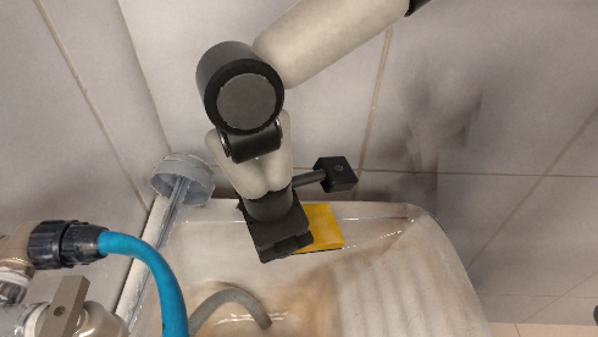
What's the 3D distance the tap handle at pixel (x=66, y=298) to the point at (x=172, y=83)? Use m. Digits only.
0.42

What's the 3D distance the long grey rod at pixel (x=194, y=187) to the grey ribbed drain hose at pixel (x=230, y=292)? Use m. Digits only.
0.20

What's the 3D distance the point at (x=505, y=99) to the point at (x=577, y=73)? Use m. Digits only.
0.10

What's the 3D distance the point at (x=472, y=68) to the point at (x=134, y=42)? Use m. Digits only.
0.49

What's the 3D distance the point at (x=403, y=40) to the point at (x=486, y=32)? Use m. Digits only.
0.11

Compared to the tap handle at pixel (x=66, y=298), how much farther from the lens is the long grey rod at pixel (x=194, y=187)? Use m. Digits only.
0.40

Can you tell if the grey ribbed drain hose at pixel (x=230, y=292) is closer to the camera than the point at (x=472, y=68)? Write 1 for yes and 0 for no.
0

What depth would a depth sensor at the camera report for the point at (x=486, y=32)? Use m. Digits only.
0.47

